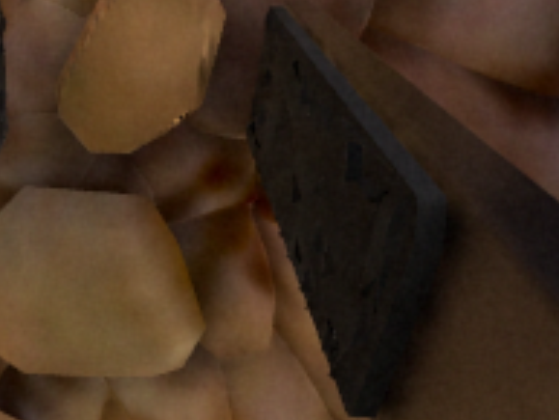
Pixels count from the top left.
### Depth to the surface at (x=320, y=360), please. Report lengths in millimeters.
About 115 millimeters from the camera.

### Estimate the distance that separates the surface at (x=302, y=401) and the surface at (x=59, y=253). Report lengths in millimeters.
Roughly 52 millimeters in a straight line.

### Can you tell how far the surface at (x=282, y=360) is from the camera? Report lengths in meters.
It's roughly 0.118 meters from the lens.

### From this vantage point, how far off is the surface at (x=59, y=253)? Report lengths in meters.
Close to 0.091 meters.

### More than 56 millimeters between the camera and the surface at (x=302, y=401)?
Yes

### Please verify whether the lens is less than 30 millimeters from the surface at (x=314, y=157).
No

